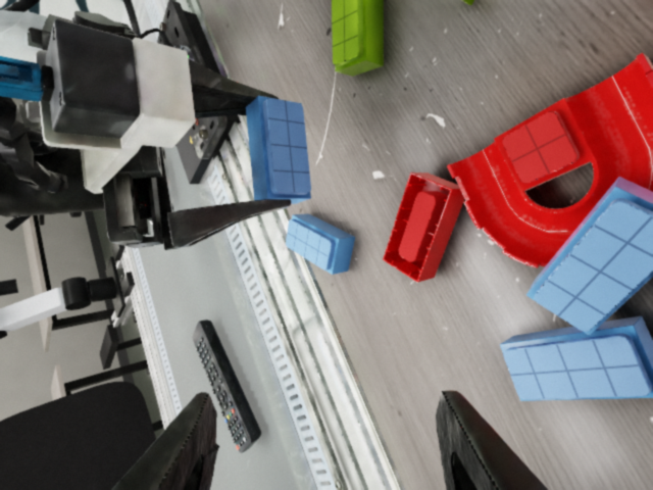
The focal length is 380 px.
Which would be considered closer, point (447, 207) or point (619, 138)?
point (619, 138)

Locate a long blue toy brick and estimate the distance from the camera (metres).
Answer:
[544,362], 0.194 metres

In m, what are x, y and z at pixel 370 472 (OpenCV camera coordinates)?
(0.038, 0.196, 0.330)

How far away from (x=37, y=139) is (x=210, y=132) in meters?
0.285

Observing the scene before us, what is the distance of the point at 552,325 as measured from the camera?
212 mm

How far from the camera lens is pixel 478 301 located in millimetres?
244

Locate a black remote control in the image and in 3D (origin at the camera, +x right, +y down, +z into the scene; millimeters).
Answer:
[231, 386], at (-119, 177, 477)

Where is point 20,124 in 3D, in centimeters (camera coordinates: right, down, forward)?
(-11.4, -4.5, 14.3)

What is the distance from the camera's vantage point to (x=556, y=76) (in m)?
0.199

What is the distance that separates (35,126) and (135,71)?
0.055 m

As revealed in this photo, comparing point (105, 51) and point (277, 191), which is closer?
point (105, 51)

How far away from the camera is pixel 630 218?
0.490 feet

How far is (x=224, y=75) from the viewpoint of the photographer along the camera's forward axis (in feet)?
1.460

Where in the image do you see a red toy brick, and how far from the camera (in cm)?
(424,207), 24.0 cm

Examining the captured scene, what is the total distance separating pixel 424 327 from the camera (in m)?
0.276

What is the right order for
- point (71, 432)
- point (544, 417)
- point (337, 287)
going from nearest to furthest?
1. point (544, 417)
2. point (337, 287)
3. point (71, 432)

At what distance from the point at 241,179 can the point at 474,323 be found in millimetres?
304

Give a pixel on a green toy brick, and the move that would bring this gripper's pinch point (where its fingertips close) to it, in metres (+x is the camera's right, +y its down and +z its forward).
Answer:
(367, 32), offset (0.029, -0.190, 0.167)

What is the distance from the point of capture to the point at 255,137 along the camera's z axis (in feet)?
0.788

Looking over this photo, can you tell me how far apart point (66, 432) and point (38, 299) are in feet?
2.952

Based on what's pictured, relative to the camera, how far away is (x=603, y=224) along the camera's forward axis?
155 mm
